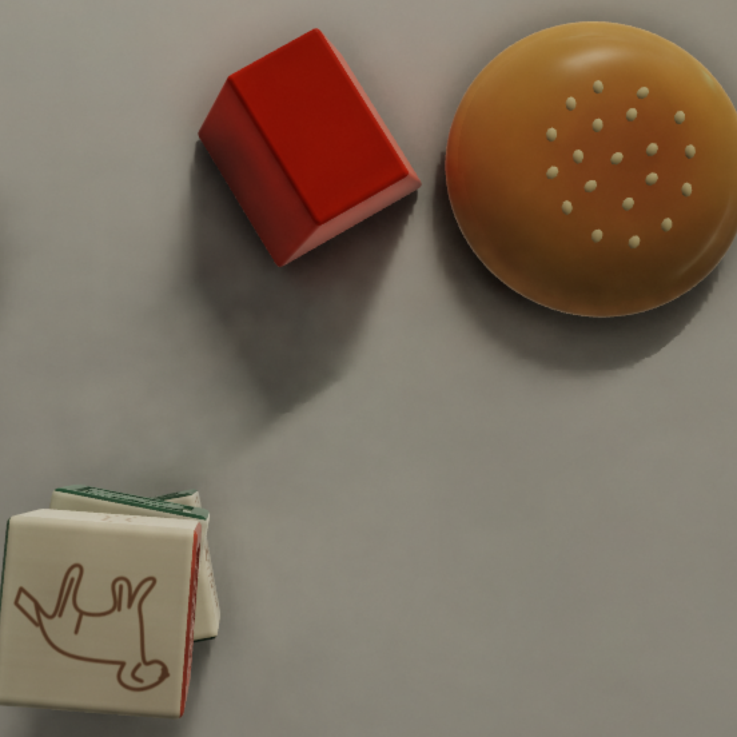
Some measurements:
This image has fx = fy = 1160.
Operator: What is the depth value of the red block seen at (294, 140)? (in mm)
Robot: About 252 mm.
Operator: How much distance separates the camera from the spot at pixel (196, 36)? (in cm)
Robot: About 28.4 cm.
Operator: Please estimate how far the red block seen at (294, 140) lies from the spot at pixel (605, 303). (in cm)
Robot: About 8.3 cm.
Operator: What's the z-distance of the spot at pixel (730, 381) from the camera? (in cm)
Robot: About 29.3 cm.
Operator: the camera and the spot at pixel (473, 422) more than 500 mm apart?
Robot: Nope.
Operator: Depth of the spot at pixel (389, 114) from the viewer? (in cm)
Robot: About 28.8 cm.
